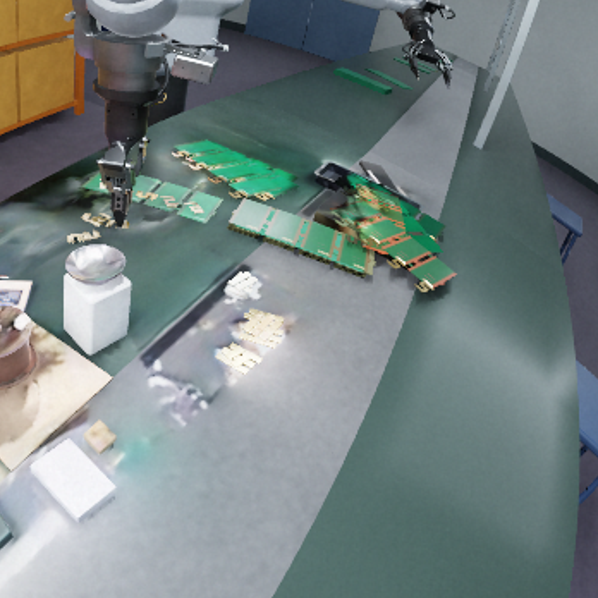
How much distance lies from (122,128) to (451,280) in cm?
51.8

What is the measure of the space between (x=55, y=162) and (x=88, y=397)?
84.07 inches

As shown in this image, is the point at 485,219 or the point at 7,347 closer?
the point at 7,347

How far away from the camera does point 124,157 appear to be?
49.8 cm

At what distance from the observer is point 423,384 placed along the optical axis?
1.813ft

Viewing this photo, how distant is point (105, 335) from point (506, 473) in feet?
1.472

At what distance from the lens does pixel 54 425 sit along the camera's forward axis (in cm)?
36.5

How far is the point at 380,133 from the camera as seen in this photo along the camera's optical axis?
1.217 meters

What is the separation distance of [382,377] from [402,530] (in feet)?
0.588

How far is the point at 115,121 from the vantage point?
48.4 cm

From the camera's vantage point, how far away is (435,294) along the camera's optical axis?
2.308 feet

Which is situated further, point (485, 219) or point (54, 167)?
point (54, 167)

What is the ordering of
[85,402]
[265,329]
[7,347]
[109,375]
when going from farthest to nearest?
[265,329] > [109,375] > [85,402] > [7,347]

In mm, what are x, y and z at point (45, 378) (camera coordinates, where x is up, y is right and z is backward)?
(-70, -228, -396)

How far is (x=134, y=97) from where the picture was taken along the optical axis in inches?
18.19

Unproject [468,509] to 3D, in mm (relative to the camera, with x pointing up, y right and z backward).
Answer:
(-197, 179, -441)

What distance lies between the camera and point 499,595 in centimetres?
37.9
